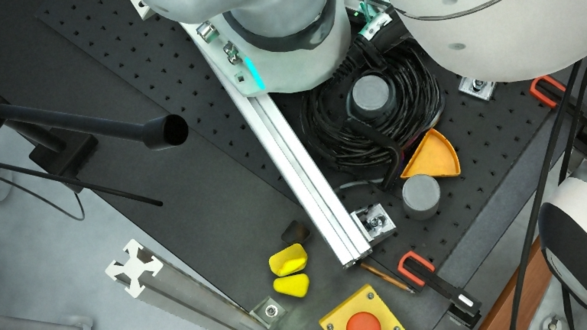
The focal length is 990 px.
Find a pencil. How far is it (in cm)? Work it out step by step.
Pixel: (394, 283)
Edge pixels: (360, 264), (416, 293)
Span in the image = sqrt((416 - 360)^2 + (293 - 264)^2) = 63 px
True span ≈ 7.3 cm
Depth = focal length * true span / span in the image = 990 * 7.3 / 63 = 114.7 cm
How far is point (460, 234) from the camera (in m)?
1.162
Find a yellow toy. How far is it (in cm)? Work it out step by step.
Pixel: (296, 286)
Edge pixels: (273, 285), (308, 285)
Span in the image = 308 - 273 = 35 px
True span ≈ 4.1 cm
Depth = focal length * true span / span in the image = 990 * 4.1 / 35 = 116.0 cm
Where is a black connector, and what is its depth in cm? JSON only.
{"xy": [376, 43], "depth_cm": 112.2}
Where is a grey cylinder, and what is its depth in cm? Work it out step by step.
Pixel: (427, 200)
Edge pixels: (402, 197), (440, 197)
Span in the image = 440 - 402 = 38 px
True span ≈ 4.1 cm
Depth = focal length * true span / span in the image = 990 * 4.1 / 38 = 106.8 cm
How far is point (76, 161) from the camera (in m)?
1.219
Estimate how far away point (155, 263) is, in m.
0.669
